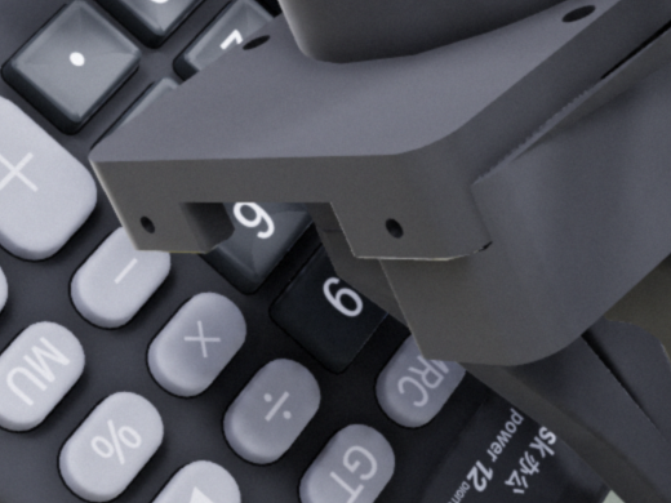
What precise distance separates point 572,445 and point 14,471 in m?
0.079

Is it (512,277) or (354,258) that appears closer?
(512,277)

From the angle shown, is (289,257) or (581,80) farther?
(289,257)

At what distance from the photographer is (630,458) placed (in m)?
0.311

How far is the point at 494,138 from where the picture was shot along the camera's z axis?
0.778ft

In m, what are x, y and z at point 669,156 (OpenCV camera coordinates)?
(0.038, -0.011, 0.257)

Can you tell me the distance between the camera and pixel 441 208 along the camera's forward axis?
0.236 metres

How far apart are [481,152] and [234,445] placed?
0.279ft

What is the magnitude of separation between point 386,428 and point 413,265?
7.8 cm

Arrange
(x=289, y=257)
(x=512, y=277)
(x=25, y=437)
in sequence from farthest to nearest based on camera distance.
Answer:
(x=289, y=257), (x=25, y=437), (x=512, y=277)

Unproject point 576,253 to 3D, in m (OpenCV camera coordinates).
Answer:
(0.026, 0.000, 0.244)

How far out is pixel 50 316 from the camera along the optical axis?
0.303m

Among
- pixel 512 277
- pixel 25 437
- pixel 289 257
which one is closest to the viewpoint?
pixel 512 277

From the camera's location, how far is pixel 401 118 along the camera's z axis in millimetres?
244

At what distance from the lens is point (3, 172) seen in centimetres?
30.6

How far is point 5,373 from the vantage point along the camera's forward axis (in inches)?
11.54

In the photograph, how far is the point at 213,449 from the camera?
0.306m

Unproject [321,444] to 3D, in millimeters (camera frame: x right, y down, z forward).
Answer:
(-2, 27, 314)

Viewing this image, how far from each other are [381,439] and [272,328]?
0.87 inches

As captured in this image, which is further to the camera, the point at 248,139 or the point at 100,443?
the point at 100,443

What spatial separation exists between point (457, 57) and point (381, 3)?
0.012 meters

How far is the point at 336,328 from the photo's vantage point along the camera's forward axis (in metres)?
0.320
